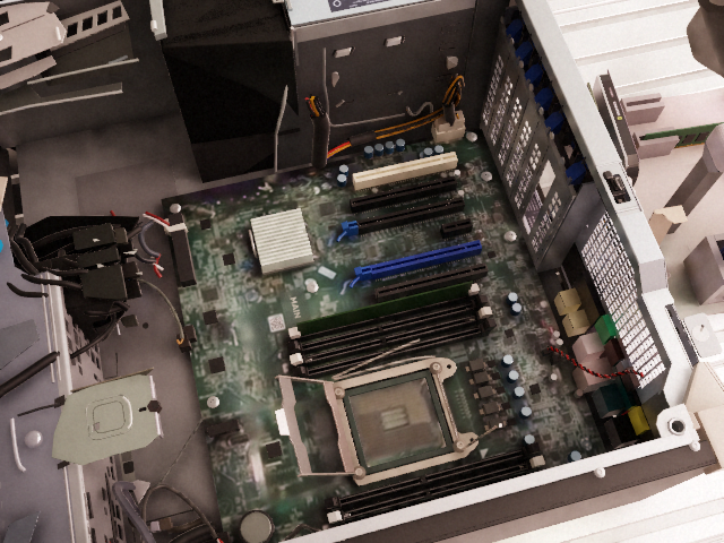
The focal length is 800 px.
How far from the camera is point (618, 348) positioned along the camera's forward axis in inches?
22.20

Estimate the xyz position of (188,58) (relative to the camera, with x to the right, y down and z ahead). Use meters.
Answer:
(-0.119, -0.146, 0.550)

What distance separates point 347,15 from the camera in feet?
1.788

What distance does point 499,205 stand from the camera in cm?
65.5

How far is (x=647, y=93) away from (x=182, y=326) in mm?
461

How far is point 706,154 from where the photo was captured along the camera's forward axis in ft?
1.865

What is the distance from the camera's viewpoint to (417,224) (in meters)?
0.647

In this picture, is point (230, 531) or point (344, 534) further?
point (230, 531)

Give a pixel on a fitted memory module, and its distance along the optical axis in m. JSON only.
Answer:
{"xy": [339, 322], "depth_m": 0.595}

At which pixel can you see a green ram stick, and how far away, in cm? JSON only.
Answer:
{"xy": [684, 140], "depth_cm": 68.7}

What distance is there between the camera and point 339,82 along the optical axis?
60.0 cm

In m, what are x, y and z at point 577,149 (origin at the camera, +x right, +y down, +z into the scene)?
(0.142, -0.080, 0.529)

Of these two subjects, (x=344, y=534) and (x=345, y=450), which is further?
(x=345, y=450)

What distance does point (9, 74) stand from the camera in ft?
1.745

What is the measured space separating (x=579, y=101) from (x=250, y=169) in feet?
0.917

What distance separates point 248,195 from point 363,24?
0.576 feet

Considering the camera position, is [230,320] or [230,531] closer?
[230,531]

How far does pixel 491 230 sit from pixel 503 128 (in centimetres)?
8.1

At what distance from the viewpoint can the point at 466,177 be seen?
66.6cm
